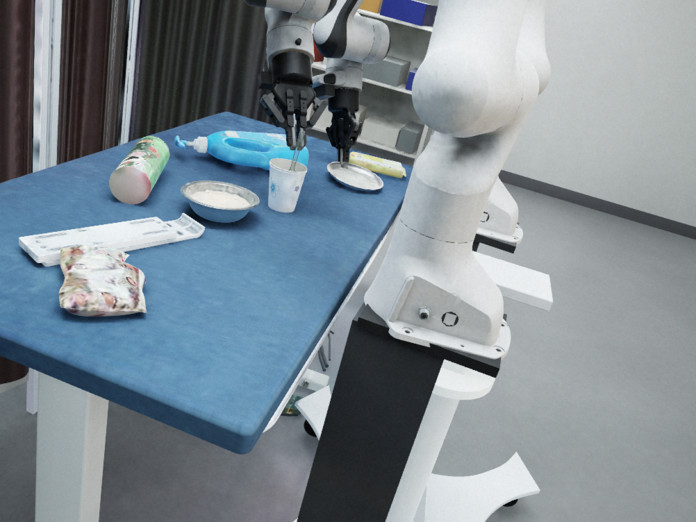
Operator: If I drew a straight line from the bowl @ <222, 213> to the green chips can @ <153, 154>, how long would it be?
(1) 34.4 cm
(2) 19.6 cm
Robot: 2
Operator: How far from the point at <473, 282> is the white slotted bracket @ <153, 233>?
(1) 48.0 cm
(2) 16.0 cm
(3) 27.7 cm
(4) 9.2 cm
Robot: 1
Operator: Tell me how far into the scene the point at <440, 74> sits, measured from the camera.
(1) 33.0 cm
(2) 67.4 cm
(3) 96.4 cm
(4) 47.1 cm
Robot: 2
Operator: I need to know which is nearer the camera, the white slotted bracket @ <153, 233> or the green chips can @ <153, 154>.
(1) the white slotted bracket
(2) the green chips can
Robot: 1
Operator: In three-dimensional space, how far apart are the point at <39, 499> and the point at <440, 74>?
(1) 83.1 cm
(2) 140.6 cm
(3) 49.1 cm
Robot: 1
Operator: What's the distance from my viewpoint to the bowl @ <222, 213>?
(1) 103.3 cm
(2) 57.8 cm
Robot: 1
